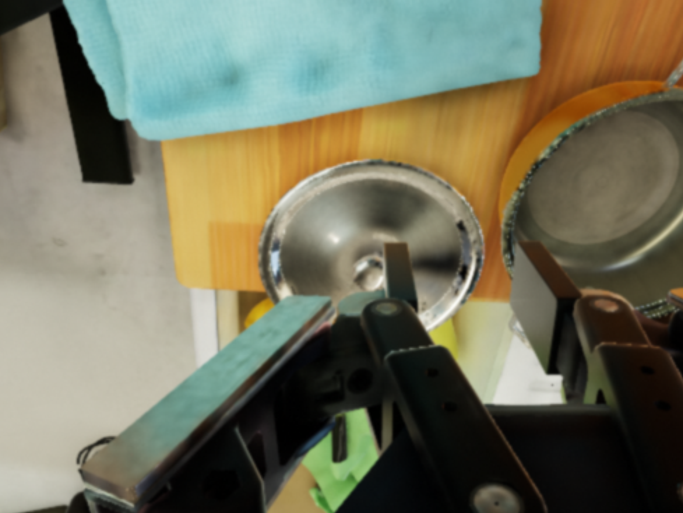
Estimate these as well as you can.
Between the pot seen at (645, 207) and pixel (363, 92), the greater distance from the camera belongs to the pot seen at (645, 207).
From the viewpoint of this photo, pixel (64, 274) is 0.95 m away.
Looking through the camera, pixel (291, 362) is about 0.11 m away.
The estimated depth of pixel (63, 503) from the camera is 1.31 m.
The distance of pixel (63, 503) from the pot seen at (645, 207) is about 1.44 m.
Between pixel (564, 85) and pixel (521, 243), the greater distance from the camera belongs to pixel (564, 85).
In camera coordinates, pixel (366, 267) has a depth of 0.24 m.
